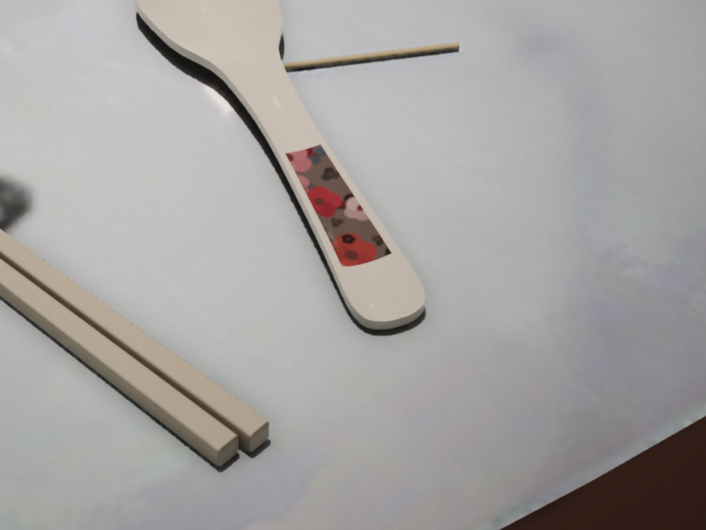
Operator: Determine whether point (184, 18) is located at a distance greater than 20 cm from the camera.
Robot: yes
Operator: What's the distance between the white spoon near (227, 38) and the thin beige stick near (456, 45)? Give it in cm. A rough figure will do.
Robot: 7
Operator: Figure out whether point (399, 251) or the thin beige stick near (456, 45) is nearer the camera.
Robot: point (399, 251)
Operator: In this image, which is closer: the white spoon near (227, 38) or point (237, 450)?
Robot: point (237, 450)
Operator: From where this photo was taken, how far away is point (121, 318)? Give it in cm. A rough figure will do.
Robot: 39
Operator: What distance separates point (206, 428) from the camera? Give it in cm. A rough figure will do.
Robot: 36
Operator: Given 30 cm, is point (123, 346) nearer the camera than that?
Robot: no
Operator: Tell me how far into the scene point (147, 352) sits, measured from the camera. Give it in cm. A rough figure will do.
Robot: 38
